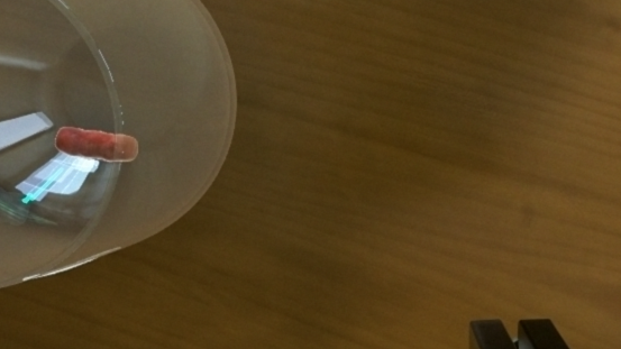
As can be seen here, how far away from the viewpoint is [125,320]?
0.275 m

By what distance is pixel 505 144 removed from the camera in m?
0.255

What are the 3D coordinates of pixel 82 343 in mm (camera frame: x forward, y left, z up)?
(278, 84, -63)

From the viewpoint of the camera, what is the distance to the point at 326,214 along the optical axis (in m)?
0.263

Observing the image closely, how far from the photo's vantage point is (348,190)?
26.1 centimetres

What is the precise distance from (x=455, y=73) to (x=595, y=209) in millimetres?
70

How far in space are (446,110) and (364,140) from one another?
0.100ft

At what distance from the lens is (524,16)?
24.6 centimetres

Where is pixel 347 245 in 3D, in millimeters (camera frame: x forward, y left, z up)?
(265, -14, -26)

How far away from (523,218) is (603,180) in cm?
3.1

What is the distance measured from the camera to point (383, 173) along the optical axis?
0.259m

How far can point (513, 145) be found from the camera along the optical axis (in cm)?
25.5

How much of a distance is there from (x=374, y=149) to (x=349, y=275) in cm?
4.7

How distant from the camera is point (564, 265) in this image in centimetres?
26.1

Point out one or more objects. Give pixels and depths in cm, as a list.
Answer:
- red jelly sweet [82,138]: 24.3 cm
